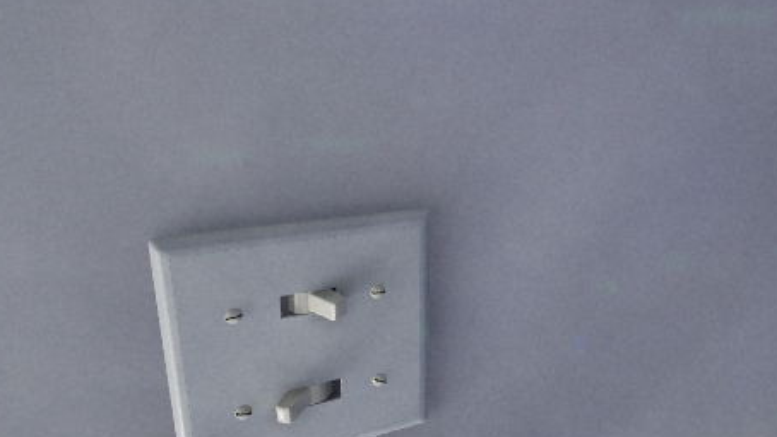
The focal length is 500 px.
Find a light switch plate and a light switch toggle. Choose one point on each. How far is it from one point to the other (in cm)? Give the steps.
Light switch plate: at (254, 364), depth ≈ 21.1 cm
Light switch toggle: at (334, 302), depth ≈ 20.6 cm
Offset in the image plane ≈ 4.5 cm
Depth offset = 21.1 − 20.6 = 0.5 cm
Straight-line distance = √(offset in the image plane² + depth offset²) = √(4.5² + 0.5²) = 4.5 cm
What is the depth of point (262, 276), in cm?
20.3
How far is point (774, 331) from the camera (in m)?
0.368
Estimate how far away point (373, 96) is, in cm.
20.9
